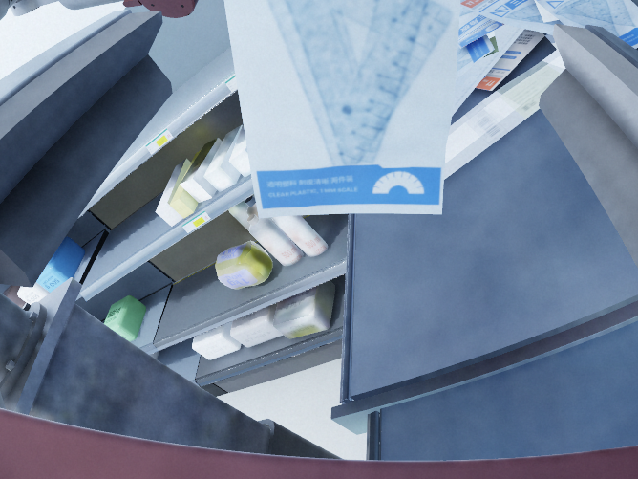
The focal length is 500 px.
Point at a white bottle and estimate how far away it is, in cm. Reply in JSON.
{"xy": [292, 223], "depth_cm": 144.6}
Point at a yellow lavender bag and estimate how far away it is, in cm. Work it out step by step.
Position in the image: (247, 257)
Edge pixels: (216, 275), (270, 257)
Span in the image = √((270 − 216)² + (275 − 257)²) = 57 px
Real span ≈ 19.0 cm
Depth = focal length × real span ÷ span in the image = 500 × 19.0 ÷ 57 = 166.7 cm
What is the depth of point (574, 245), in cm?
26.5
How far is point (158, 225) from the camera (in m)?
1.47
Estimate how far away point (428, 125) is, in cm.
17.6
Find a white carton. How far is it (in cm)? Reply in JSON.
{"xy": [165, 212], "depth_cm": 133.9}
